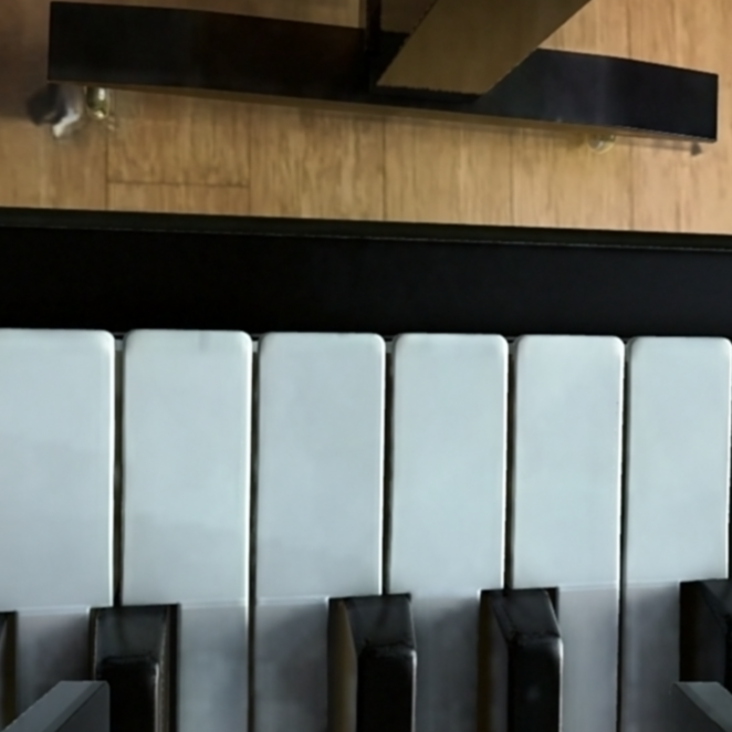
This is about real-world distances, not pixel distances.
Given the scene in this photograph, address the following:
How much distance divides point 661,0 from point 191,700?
1.026 m

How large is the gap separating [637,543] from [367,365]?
64 mm

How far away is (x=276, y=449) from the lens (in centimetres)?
16.4

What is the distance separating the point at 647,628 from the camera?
17.9 centimetres

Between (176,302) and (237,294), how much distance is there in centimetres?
1.2

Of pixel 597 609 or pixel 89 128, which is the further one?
pixel 89 128

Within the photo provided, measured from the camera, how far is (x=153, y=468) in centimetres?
16.0

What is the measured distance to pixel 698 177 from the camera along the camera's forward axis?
101.1 centimetres

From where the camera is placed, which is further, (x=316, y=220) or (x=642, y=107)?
(x=642, y=107)

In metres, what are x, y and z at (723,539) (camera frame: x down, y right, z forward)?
(0.034, 0.071, 0.182)

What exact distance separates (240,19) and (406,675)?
0.721 metres

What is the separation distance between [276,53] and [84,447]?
2.255ft

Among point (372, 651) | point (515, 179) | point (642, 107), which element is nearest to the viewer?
point (372, 651)

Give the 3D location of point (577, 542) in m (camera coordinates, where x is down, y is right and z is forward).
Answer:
(0.034, 0.041, 0.176)

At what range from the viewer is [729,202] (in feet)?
3.338

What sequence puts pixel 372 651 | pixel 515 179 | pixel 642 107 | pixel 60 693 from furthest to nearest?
pixel 515 179 > pixel 642 107 > pixel 372 651 > pixel 60 693

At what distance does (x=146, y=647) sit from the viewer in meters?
0.152

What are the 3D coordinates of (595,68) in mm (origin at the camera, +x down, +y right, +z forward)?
(-275, 212, 844)

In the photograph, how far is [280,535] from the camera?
0.165 metres

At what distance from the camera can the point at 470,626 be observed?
17.2 centimetres

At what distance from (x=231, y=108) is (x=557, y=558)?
81.3 cm

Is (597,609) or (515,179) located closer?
(597,609)

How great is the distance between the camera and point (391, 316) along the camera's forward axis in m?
0.189
